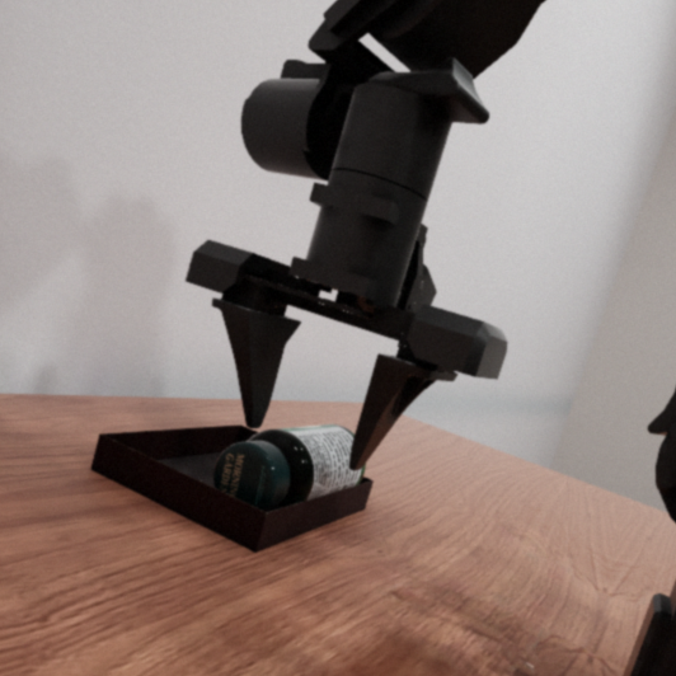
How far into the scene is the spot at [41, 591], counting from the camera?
23.3 cm
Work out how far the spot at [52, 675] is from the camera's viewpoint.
19.0 cm
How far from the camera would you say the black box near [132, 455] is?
35.3 cm
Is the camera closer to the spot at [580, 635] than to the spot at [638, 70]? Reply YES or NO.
YES
